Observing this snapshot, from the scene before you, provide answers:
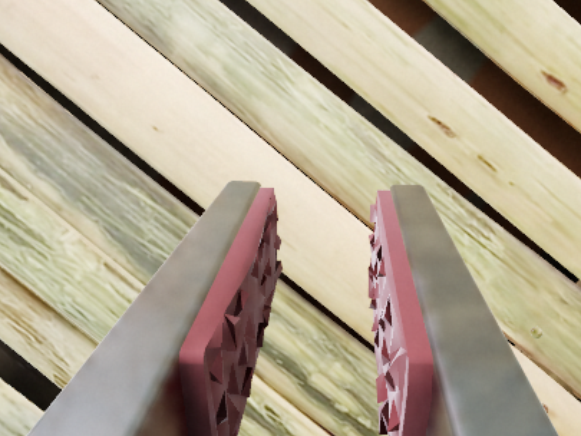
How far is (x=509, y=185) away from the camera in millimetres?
147

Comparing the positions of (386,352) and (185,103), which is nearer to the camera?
(386,352)

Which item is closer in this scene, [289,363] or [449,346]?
[449,346]

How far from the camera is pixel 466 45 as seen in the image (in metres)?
0.172

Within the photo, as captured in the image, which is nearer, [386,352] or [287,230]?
[386,352]

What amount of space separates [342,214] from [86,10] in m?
0.107

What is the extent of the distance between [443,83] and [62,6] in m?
0.126

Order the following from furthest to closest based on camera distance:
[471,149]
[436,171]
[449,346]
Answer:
[436,171], [471,149], [449,346]

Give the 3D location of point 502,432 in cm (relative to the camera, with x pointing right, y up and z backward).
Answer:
(1.4, -1.4, -2.7)

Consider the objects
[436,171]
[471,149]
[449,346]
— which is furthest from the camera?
[436,171]

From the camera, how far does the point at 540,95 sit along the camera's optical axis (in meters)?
0.148

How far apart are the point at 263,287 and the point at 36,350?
0.477ft

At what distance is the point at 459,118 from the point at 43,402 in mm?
194

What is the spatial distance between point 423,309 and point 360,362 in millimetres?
126

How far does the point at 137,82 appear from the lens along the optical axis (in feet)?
0.503

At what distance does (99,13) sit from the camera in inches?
6.26

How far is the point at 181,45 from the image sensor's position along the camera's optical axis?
16.4 centimetres

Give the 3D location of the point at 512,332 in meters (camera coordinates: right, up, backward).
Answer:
(0.082, -0.042, -0.158)

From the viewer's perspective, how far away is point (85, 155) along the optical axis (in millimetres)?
162

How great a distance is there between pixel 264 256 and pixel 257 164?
0.300 ft

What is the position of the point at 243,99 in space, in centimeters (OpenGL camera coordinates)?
(-1.6, 4.1, -16.2)

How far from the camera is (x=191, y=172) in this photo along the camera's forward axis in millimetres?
155

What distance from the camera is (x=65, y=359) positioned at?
168mm
